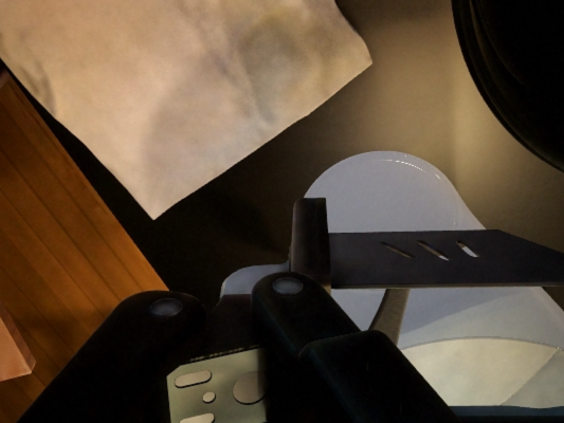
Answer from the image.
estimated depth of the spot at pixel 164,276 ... 793 mm
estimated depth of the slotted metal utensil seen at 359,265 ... 159 mm
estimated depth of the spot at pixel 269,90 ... 669 mm
